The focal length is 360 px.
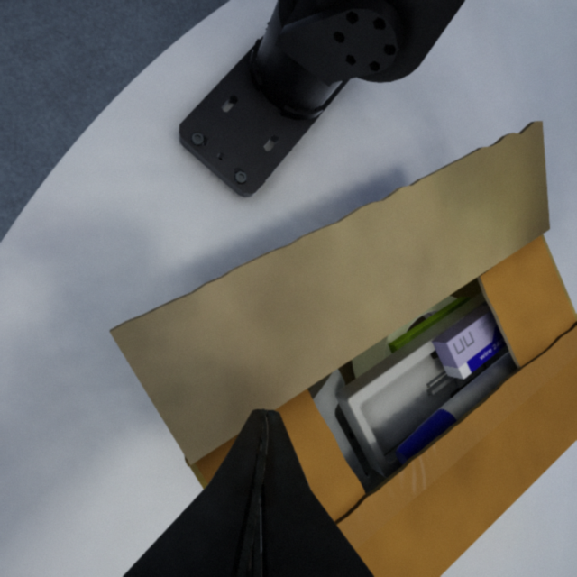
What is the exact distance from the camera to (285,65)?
235mm

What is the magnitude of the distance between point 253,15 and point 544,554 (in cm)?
57.9

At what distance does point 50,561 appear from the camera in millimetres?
230

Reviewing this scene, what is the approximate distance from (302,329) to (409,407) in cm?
12.5

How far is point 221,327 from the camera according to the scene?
14.8 cm

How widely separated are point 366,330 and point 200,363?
83 mm

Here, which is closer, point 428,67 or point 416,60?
point 416,60

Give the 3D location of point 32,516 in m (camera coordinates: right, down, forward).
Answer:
(-0.160, 0.143, 0.228)

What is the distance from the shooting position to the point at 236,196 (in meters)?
0.280

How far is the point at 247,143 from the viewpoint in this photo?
0.880ft

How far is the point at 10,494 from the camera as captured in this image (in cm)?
22.4

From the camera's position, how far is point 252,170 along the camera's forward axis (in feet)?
0.882

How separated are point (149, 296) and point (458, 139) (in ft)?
1.056

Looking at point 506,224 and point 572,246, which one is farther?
point 572,246

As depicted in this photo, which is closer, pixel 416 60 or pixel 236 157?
pixel 416 60

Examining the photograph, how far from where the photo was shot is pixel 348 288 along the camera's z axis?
172 millimetres

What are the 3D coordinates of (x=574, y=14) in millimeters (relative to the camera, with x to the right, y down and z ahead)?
(334, -319, 424)
